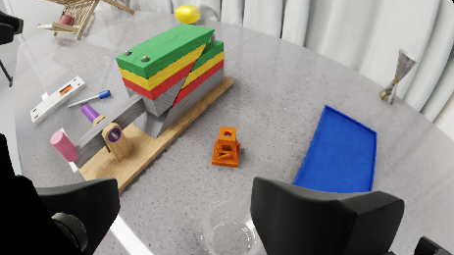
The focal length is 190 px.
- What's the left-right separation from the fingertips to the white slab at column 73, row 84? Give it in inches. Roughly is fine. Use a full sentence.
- With respect to the gripper tips, the lateral displacement of the white slab at column 73, row 84 is 11 in left.
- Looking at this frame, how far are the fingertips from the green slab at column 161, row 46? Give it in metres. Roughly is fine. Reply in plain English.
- Straight-line range from the fingertips to the green slab at column 161, row 46: 0.17 m.
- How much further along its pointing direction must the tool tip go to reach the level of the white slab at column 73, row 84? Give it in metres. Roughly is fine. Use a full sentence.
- The approach-axis offset between the TCP and the white slab at column 73, row 84 is 0.26 m.
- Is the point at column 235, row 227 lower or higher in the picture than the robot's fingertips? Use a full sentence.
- In the picture, the point at column 235, row 227 appears lower than the robot's fingertips.
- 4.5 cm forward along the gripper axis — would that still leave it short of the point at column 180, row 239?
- Yes
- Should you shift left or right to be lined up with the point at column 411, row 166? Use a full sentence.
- In the photo, the point at column 411, row 166 is found to the right of the gripper.
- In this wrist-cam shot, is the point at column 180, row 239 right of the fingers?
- No
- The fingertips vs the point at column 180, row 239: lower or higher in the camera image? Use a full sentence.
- In the camera image, the fingertips appear higher than the point at column 180, row 239.
